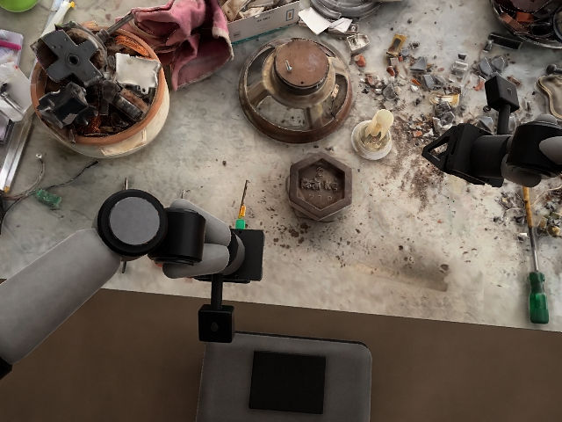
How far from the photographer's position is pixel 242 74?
32.08 inches

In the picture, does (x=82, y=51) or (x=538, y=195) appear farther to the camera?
(x=538, y=195)

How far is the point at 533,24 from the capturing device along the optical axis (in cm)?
83.7

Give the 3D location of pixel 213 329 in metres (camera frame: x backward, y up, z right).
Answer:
(-0.553, -0.142, -0.081)

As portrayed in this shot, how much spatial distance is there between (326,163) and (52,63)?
0.442 meters

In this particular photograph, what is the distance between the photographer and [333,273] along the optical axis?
747 millimetres

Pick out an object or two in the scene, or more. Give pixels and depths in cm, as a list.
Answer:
- black motor [69, 106]: 65.9 cm
- dark brown hexagonal weight [313, 175]: 75.2 cm
- dark grey cross-shaped component [55, 56]: 67.6 cm
- green handled screwdriver [537, 314]: 73.1 cm

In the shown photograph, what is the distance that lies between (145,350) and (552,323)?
111.6 centimetres

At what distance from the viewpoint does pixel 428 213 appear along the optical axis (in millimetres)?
784

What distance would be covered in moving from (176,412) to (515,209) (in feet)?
3.634

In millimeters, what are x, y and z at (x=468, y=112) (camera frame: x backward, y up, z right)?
(-835, 180, 341)

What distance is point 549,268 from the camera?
775mm

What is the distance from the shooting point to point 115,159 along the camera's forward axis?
0.767m

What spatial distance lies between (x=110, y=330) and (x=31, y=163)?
2.659 feet

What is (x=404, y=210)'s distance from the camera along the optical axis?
0.782 meters

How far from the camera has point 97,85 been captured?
73.4 cm

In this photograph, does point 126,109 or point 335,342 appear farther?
point 335,342
